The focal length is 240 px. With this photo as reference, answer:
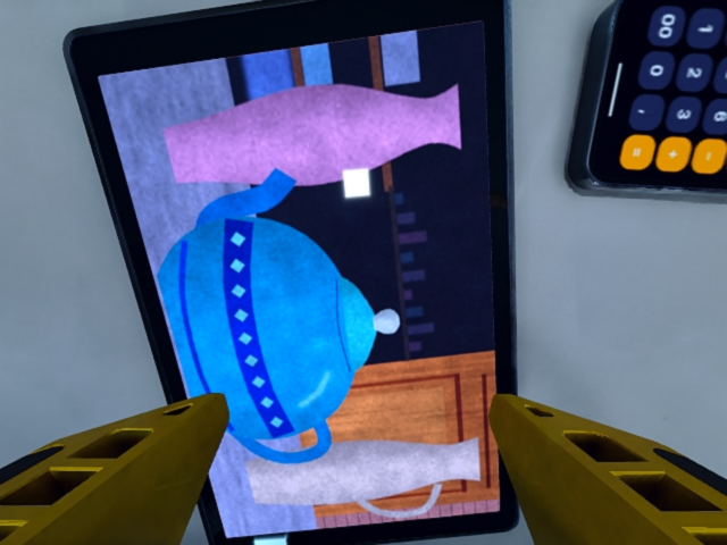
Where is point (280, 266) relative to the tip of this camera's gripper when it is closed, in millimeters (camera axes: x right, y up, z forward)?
(-34, 50, 19)

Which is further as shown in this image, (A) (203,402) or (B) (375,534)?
(B) (375,534)

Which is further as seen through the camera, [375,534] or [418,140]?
[375,534]

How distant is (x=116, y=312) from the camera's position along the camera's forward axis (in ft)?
0.41

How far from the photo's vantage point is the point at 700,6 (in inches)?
3.59

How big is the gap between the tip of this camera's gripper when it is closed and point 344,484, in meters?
0.07

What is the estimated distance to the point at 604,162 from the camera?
0.330ft

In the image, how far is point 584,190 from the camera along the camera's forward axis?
0.370ft

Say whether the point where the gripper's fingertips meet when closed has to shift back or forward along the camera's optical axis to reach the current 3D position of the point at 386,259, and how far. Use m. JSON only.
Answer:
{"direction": "forward", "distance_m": 0.019}

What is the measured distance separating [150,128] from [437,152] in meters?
0.12

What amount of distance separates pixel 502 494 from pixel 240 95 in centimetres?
22.4

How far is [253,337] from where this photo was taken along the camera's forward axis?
4.33 inches

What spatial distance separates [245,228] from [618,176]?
161mm

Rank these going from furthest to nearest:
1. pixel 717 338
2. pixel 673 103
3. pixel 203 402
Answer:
pixel 717 338
pixel 673 103
pixel 203 402

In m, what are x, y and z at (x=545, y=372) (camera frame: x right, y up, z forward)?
(0.099, -0.055, 0.129)

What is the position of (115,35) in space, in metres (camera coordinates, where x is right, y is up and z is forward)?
(-0.094, 0.089, 0.090)

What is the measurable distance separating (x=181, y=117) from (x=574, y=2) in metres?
0.17

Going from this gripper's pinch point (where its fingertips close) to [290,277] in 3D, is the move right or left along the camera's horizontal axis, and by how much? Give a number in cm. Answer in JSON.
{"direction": "left", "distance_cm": 3.0}

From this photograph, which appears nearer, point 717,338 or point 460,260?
point 460,260

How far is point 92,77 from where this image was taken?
9.2cm

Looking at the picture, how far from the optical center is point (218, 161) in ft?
0.32

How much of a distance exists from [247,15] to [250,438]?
0.599ft

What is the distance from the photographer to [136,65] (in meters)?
0.09

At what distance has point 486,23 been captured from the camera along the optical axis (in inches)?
3.49

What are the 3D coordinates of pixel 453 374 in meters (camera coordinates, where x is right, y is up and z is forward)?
(0.043, -0.048, 0.113)

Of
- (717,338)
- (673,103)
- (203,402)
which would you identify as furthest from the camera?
(717,338)

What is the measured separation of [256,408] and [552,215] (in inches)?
6.78
